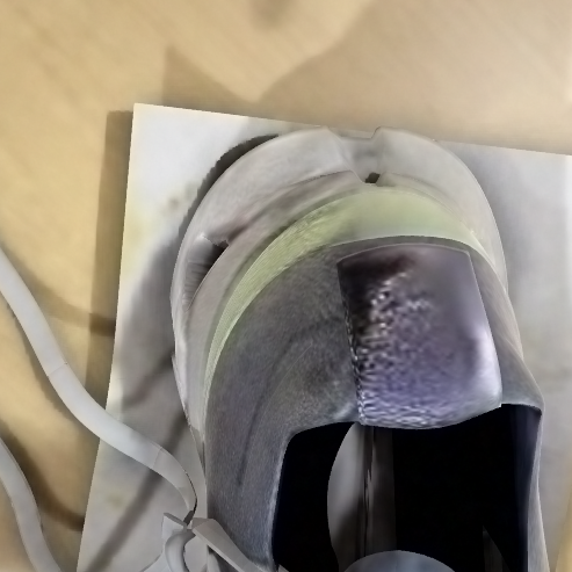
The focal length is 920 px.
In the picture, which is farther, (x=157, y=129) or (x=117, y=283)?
(x=117, y=283)

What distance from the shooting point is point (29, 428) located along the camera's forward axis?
25.4 cm

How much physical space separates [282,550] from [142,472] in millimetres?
43

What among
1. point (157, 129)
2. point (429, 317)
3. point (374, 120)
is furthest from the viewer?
point (374, 120)

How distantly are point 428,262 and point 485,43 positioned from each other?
0.12 metres

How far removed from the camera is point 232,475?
0.605 feet

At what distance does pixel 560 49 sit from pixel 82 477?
178mm

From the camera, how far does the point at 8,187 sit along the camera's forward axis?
24.6cm

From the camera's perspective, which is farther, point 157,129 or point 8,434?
point 8,434

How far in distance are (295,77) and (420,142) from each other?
0.04m

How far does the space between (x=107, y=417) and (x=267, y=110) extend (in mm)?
91

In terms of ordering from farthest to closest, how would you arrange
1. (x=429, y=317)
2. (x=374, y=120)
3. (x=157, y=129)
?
(x=374, y=120)
(x=157, y=129)
(x=429, y=317)

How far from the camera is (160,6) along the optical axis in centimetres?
24.3

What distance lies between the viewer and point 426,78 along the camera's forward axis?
0.822 feet

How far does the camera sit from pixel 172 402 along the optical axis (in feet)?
0.82

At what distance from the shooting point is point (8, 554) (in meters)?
0.26

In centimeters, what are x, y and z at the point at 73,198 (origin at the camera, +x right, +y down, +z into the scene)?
(-5.6, -2.3, 24.7)

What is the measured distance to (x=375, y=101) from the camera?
25.0cm

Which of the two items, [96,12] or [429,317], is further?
[96,12]

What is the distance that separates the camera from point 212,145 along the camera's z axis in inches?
9.46

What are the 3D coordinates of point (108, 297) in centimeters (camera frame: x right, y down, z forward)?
(-4.8, 0.3, 25.1)

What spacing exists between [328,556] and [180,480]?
0.157ft

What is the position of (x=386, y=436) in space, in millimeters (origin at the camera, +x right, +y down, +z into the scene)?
(25, 38, 226)
